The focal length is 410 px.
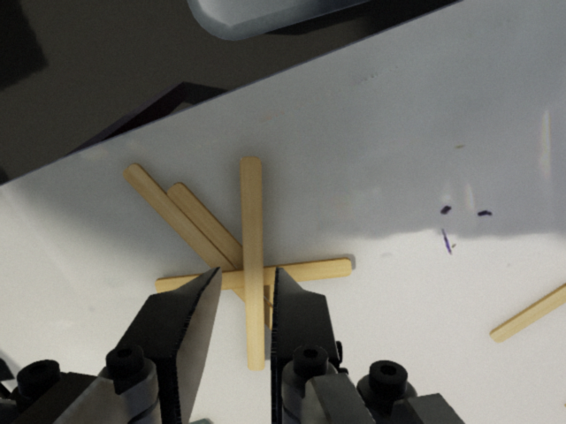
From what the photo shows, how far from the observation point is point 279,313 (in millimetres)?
95

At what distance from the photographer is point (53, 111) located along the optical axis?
85.5 centimetres

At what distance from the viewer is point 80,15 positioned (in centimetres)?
77.7

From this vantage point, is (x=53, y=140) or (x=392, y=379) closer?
(x=392, y=379)

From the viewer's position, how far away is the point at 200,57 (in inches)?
31.90

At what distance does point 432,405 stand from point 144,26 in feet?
2.852

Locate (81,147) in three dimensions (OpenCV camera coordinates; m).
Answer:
(-0.218, -0.070, 0.448)

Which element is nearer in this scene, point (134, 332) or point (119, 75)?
point (134, 332)

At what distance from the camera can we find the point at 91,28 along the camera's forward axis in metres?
0.787

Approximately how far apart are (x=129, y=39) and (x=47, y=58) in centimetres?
17.0

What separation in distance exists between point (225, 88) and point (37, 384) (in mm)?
822

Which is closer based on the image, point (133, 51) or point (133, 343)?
point (133, 343)

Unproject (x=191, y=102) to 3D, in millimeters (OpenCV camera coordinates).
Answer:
(-187, -225, 847)

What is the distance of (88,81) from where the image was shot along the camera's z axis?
829mm

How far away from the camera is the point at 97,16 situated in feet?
2.550

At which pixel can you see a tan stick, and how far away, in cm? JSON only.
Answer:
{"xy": [332, 266], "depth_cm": 18.6}

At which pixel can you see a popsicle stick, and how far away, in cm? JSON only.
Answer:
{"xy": [162, 199], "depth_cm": 17.4}

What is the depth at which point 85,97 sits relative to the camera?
2.765 ft
